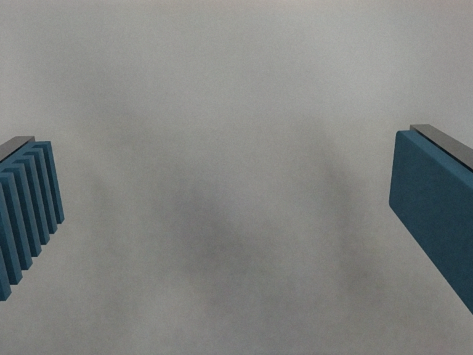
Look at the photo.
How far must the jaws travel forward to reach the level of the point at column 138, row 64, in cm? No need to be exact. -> 5cm
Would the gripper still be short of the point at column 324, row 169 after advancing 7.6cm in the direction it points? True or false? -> false
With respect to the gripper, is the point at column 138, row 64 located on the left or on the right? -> left
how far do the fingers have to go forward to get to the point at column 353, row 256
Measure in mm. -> 42mm
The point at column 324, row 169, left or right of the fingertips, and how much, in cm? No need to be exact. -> right by 3cm
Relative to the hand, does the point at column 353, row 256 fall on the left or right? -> right
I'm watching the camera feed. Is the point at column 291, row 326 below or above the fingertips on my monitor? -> below
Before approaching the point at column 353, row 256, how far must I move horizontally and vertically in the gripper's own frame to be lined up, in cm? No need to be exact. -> right by 4cm; down by 4cm
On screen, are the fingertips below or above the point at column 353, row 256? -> above
